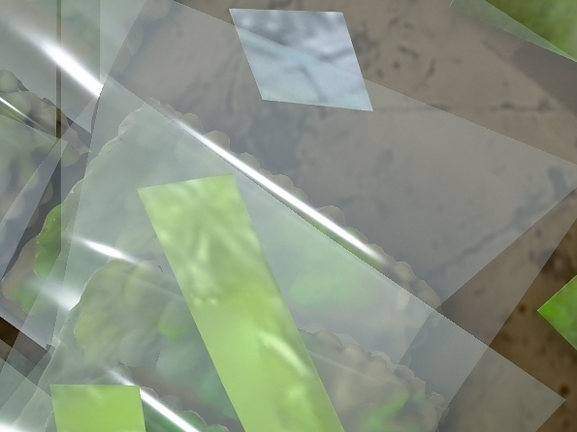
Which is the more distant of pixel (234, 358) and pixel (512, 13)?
Pixel (512, 13).
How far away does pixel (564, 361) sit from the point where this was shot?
0.56 m.
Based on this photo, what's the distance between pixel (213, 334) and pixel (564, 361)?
0.09 m.
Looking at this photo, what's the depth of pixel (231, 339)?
0.50 m.
